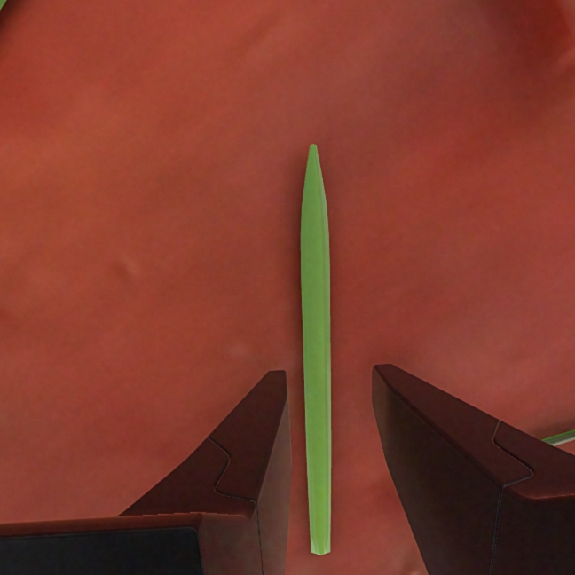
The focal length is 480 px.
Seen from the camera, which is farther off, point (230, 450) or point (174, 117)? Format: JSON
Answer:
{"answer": "point (174, 117)"}
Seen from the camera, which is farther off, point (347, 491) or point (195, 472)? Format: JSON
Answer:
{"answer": "point (347, 491)"}
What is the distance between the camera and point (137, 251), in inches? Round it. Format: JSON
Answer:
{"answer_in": 4}
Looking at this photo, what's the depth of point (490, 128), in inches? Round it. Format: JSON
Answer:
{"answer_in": 4}
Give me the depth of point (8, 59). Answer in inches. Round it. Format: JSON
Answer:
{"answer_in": 4}
